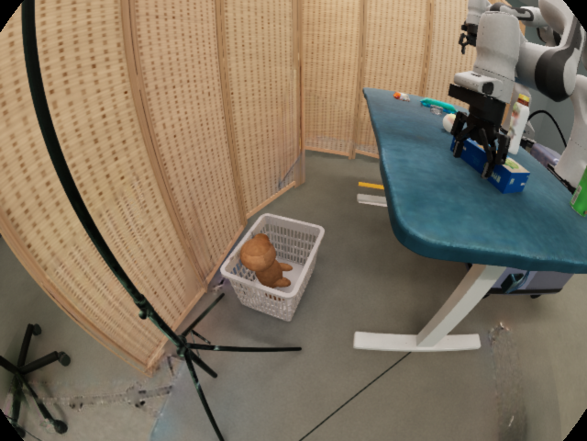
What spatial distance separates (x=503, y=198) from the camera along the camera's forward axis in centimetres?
33.6

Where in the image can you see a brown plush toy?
(258, 259)

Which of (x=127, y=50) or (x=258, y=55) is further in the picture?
(x=258, y=55)

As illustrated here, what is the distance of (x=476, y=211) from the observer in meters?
0.305

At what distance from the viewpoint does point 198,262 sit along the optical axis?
0.971 meters

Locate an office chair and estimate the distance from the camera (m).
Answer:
[58, 356], 0.585 m

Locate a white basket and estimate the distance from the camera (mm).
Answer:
[298,285], 785 mm

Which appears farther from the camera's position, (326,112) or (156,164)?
(326,112)

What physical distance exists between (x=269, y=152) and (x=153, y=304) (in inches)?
39.11

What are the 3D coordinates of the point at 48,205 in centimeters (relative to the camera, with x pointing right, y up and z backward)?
(-54.3, 3.4, -33.1)

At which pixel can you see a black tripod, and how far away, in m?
[49, 135], 0.167 m

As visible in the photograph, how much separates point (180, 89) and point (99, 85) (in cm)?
32.2

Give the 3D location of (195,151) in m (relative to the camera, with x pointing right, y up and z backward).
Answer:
(-0.369, 0.262, -0.830)

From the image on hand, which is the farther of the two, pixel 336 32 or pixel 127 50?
pixel 336 32

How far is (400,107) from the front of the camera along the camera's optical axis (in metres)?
0.865

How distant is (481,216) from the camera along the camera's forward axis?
296 mm

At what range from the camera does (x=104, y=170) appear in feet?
1.516

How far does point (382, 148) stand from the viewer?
1.585ft

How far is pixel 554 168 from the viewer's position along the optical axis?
19.18 inches

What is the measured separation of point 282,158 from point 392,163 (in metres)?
1.109

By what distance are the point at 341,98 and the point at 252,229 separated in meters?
1.404

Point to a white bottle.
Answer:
(521, 117)
